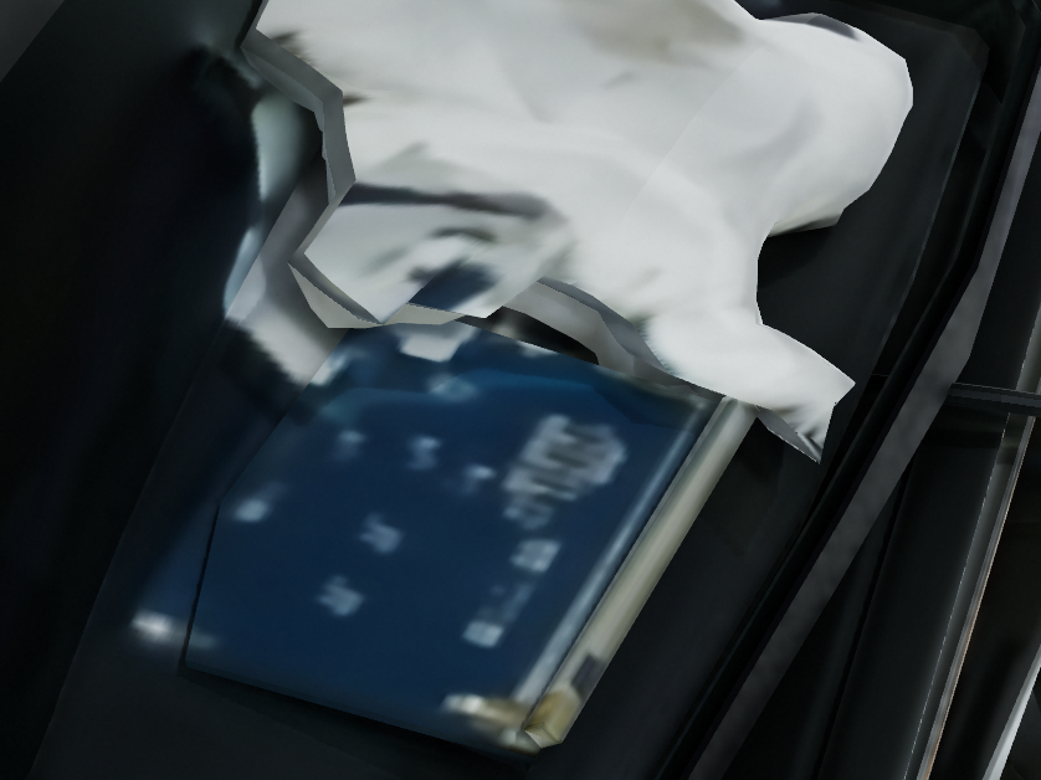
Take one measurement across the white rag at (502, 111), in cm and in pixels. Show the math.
Real size ≈ 9.3 cm
Edges: (243, 40), (845, 206)
Apparent size = √((845 − 243)² + (206 − 40)²) = 624 px
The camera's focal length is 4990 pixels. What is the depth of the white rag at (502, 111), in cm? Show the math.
Depth = focal length × real size / apparent size = 4990 × 9.3 / 624 = 74.4 cm
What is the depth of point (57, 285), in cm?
71.2
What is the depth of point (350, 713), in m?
0.688
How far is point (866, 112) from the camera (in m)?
0.735
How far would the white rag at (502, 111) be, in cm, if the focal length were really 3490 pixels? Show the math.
Depth = focal length × real size / apparent size = 3490 × 9.3 / 624 = 52.0 cm
